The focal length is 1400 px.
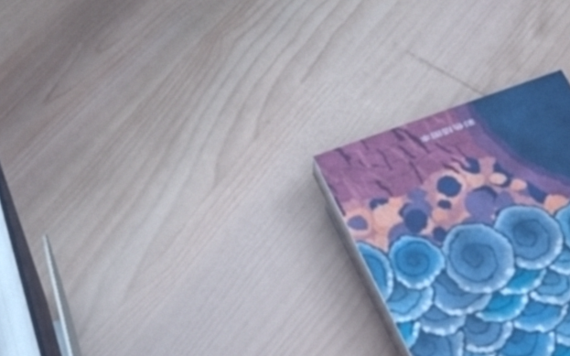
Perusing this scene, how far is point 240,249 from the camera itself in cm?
82.8

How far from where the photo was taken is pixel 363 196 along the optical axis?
0.791m

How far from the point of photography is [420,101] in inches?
34.71

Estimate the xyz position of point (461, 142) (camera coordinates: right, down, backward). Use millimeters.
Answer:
(103, -21, -809)

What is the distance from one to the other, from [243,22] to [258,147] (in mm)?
97

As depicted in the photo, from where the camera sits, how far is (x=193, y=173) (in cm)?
85.5

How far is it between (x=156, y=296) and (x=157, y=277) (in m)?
0.012

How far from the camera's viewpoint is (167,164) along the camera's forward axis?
33.80 inches

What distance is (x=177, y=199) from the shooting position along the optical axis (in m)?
0.846

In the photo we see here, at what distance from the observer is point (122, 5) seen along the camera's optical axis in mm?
921

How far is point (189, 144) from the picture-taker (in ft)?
2.841

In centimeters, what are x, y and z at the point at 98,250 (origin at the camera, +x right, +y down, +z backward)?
(-11.0, 4.3, -82.8)

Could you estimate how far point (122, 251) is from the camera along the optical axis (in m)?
0.828

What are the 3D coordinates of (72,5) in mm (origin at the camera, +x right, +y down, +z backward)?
(-139, -114, -922)
